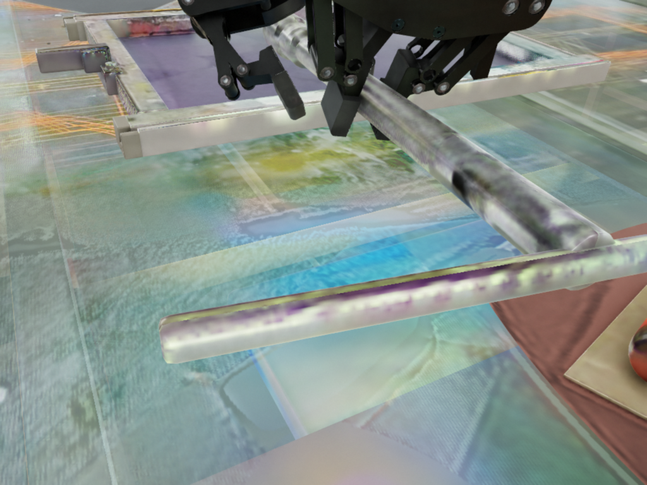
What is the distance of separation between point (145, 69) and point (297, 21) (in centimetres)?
38.1

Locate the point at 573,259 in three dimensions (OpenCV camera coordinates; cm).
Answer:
(5.1, 0.4, 11.2)

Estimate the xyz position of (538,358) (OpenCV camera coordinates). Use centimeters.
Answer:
(11.4, 6.2, 28.9)

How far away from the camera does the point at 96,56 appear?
21.48 inches

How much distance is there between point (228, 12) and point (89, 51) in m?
0.33

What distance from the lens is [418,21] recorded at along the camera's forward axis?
18.1cm

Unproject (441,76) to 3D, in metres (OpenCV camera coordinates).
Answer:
(0.046, -0.064, 0.210)

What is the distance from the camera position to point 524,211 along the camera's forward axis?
127mm

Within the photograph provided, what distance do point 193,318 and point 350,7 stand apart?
0.12 metres

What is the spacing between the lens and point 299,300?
9.6 centimetres

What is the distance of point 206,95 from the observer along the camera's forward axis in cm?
57.0

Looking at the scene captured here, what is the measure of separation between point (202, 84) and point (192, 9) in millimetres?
352

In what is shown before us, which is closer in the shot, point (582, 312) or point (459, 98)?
point (582, 312)

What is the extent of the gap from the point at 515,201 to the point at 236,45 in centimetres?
66.0

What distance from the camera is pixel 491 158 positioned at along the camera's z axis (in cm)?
14.7

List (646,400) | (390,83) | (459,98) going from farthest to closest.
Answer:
(459,98) > (646,400) > (390,83)

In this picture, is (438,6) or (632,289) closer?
(438,6)

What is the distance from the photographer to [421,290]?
102mm

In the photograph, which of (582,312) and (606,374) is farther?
(582,312)

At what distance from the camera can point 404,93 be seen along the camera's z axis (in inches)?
8.42

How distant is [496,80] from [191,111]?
331 mm

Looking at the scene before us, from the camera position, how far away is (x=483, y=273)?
106 mm

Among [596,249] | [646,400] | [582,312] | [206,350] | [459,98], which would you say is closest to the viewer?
[206,350]
